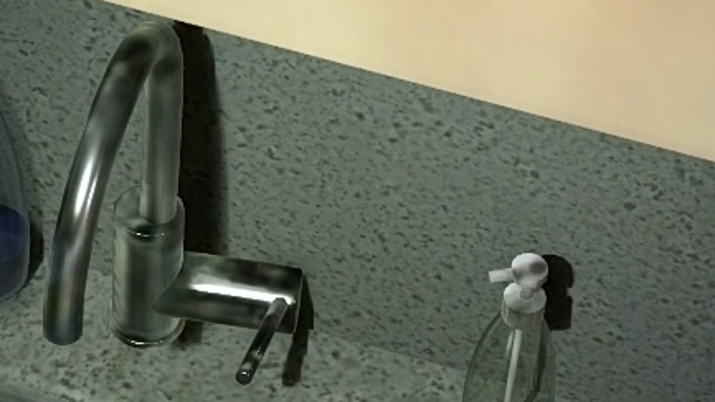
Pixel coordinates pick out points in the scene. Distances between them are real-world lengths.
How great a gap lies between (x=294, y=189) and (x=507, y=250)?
5.86 inches

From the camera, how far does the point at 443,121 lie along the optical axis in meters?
2.31

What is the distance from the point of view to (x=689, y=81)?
5.954ft

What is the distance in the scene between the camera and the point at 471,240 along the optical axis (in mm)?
2392

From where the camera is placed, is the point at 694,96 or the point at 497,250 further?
the point at 497,250

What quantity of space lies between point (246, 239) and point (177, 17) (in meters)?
0.58

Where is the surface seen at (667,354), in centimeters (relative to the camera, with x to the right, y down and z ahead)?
(20.9, 10.3, 241.8)

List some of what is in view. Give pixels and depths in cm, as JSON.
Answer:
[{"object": "tap spout", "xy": [132, 62], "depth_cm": 218.1}, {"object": "tap mixer", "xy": [273, 283], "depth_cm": 244.9}, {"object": "clear soap dispenser", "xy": [514, 382], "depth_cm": 237.7}]

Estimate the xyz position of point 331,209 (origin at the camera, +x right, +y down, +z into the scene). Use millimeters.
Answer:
(-18, 6, 2409)

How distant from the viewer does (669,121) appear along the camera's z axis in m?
1.84

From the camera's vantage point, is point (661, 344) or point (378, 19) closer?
point (378, 19)

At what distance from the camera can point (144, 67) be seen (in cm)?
218.6

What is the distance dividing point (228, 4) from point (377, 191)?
0.53m

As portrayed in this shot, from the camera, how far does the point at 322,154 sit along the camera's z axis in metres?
2.37

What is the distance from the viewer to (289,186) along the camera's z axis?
2405 mm

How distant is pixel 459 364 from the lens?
2489mm

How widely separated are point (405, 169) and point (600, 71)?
54.1 cm

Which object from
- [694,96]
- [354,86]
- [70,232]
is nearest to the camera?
[694,96]
